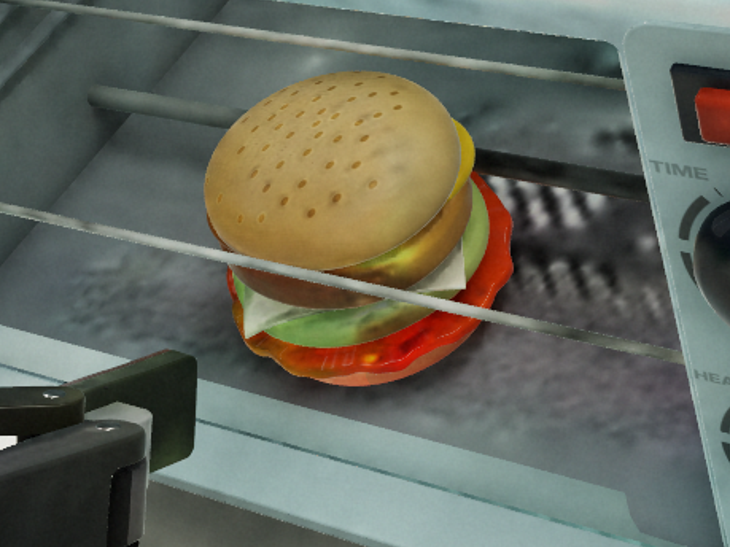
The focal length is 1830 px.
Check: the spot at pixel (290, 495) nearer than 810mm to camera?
yes
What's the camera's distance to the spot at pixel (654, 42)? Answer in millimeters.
301mm
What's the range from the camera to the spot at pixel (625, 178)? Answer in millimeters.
480mm
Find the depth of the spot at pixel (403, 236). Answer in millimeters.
448mm
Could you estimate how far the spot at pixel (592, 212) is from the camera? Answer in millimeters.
505mm
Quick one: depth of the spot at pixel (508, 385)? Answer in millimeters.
468mm
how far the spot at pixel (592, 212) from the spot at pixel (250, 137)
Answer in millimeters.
101mm
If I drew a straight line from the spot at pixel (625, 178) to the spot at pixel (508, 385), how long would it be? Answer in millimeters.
64mm
